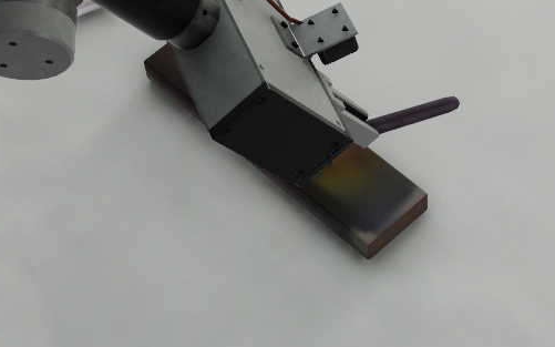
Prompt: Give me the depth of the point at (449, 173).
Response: ~109.4 centimetres.

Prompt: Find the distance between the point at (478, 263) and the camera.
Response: ~105.2 centimetres.

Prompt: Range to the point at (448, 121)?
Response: ~112.0 centimetres.

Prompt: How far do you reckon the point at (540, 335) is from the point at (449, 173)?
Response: ~13.9 centimetres.

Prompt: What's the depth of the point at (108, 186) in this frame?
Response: ~110.9 centimetres.

